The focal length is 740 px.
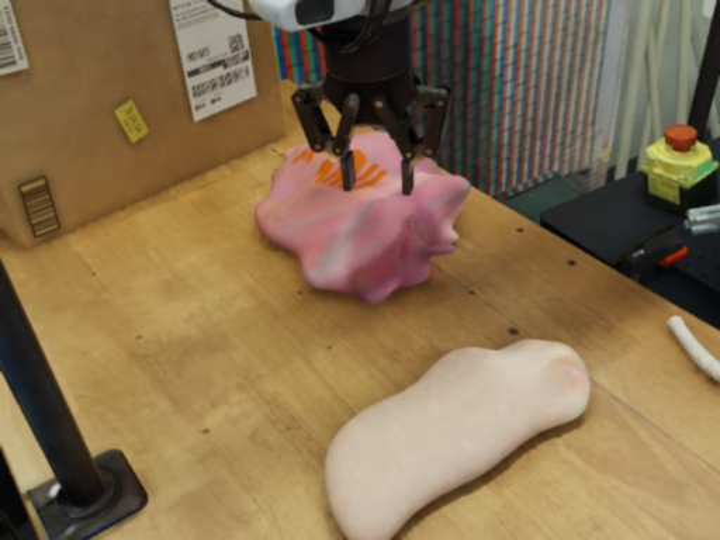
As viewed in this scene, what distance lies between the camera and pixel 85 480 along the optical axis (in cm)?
56.1

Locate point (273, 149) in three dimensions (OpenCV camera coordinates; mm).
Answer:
(-122, -170, 1043)

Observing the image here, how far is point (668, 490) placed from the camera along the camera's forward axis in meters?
0.568

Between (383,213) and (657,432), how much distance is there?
335 mm

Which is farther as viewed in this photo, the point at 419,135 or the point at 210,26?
the point at 419,135

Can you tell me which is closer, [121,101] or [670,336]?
[670,336]

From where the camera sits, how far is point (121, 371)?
70.5 centimetres

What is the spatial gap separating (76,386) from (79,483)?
155mm

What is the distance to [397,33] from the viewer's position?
579 mm

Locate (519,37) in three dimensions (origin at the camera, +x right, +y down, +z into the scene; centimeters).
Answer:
(39.0, -56.8, 180.6)

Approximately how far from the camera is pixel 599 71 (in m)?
2.023

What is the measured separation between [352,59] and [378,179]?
0.269 m

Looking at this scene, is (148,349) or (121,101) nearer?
(148,349)

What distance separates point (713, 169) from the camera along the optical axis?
40.84 inches

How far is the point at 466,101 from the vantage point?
1.814 meters

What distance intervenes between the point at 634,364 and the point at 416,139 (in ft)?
0.935

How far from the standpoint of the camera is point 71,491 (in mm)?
562
